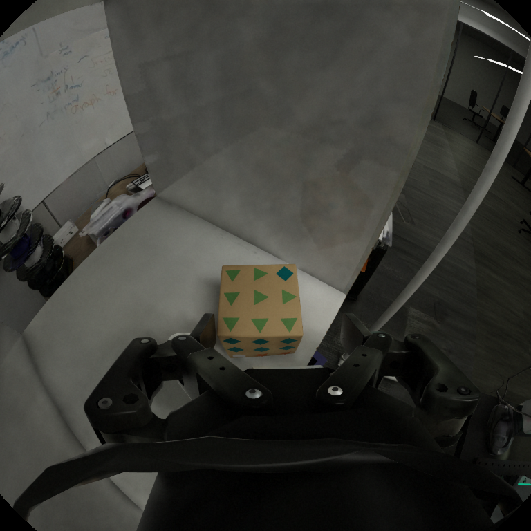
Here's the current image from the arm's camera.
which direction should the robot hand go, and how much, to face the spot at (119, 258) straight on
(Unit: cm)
Left: 18.9 centimetres, up: 3.3 centimetres
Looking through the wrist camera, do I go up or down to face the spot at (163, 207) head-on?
Up
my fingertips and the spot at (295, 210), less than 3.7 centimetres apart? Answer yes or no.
No
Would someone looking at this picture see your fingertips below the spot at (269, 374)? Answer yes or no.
No
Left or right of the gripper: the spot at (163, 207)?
Left
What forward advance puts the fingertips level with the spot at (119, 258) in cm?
9.9 centimetres
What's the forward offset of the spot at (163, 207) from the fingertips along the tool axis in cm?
16.0 centimetres
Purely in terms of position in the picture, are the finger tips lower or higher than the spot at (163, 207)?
Lower
